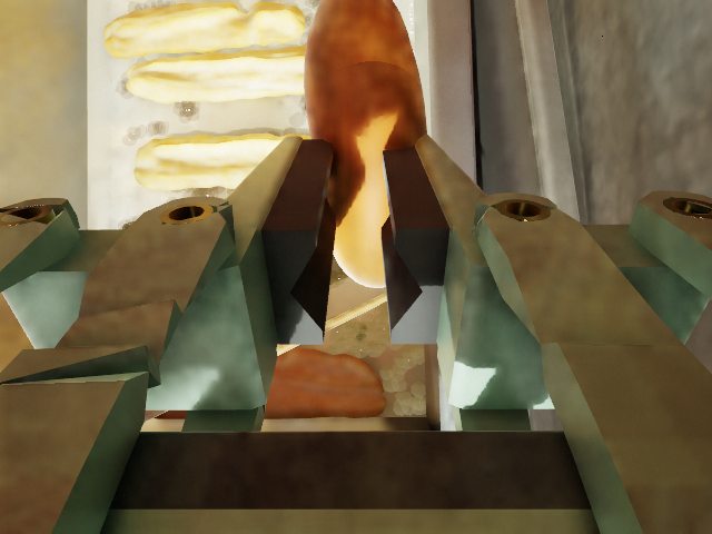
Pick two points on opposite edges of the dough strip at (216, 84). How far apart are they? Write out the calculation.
True size: about 6.3 cm
Endpoints: (214, 52), (218, 102)
Apparent size = sqrt((218 - 214)^2 + (102 - 52)^2) = 50 px
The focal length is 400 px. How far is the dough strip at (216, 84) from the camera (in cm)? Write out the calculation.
Distance = focal length * true size / apparent size = 400 * 6.3 / 50 = 50.4 cm
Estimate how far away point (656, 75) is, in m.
0.226
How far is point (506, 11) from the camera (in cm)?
33.9
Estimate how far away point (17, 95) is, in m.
0.445
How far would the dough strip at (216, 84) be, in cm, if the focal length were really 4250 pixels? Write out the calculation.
Distance = focal length * true size / apparent size = 4250 * 6.3 / 50 = 535.5 cm
